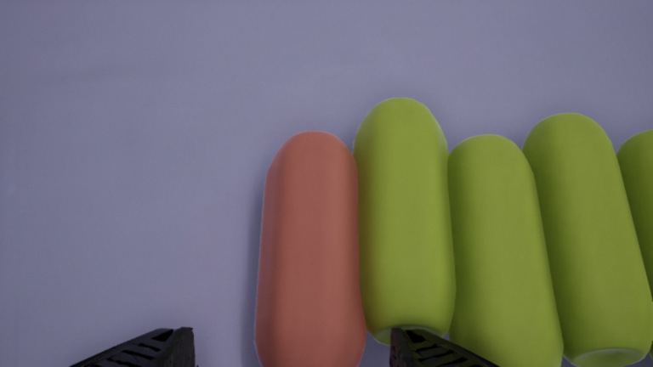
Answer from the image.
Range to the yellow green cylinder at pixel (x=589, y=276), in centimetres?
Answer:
12.2
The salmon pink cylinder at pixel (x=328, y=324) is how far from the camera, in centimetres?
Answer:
11.7
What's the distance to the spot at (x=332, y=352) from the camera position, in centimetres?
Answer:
11.6
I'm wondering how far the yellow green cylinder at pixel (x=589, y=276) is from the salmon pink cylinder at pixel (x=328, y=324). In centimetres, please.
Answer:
4.8
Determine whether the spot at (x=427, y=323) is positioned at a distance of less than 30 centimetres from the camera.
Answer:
yes
